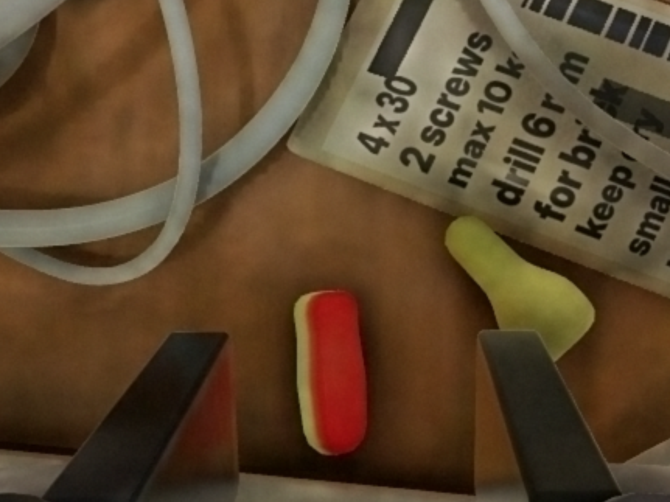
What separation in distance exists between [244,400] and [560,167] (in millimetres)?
68

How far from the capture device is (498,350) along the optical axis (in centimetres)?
8.5

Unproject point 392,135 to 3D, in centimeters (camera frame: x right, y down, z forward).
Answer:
(1.0, -2.0, 13.3)

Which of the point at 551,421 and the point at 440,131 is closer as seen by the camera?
the point at 551,421

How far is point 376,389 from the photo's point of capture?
0.451 ft

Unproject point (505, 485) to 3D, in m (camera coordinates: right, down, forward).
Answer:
(0.015, 0.021, 0.070)

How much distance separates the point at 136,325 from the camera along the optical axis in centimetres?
14.2

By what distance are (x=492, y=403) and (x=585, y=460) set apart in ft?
0.057

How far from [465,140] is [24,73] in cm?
8.1

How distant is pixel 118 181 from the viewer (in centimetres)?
14.2

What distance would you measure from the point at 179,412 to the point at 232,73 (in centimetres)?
8.2

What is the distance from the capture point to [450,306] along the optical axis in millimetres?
136

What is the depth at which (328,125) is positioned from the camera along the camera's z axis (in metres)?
0.136

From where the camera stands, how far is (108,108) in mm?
143

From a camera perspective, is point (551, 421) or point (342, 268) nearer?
point (551, 421)

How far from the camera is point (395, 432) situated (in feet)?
0.450

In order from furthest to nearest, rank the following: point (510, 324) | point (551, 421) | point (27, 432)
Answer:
point (27, 432)
point (510, 324)
point (551, 421)
